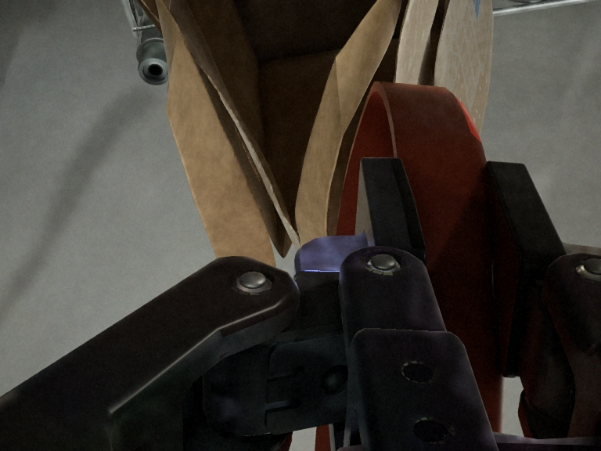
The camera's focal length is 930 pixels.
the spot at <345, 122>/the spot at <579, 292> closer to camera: spot at <579, 292>
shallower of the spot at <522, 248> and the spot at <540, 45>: spot at <522, 248>
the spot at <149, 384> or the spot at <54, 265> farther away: spot at <54, 265>
